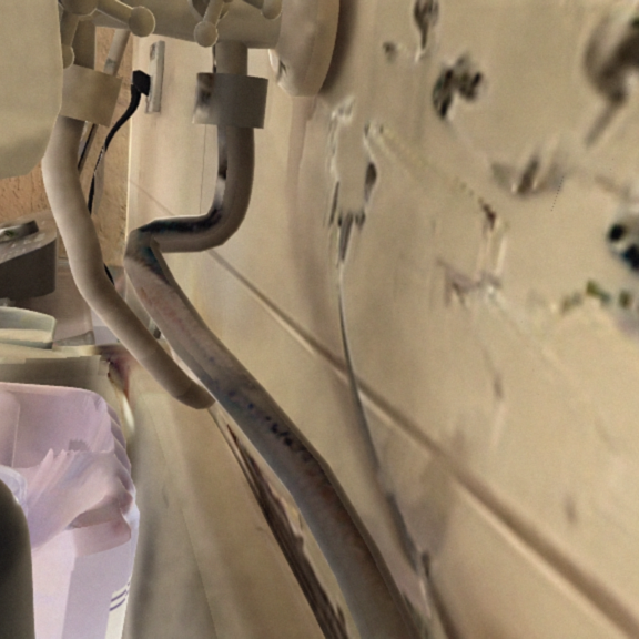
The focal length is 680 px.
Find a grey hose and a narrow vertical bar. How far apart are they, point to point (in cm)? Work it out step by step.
Grey hose: at (338, 517), depth ≈ 22.0 cm
Narrow vertical bar: at (155, 101), depth ≈ 82.8 cm
Difference across the image ≈ 37.8 cm
Depth difference = 82.8 - 22.0 = 60.8 cm
Distance = sqrt(difference across the image^2 + depth difference^2) = sqrt(37.8^2 + 60.8^2) = 71.6 cm
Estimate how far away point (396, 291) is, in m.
0.24
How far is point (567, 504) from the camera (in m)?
0.15
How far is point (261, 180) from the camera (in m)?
0.41
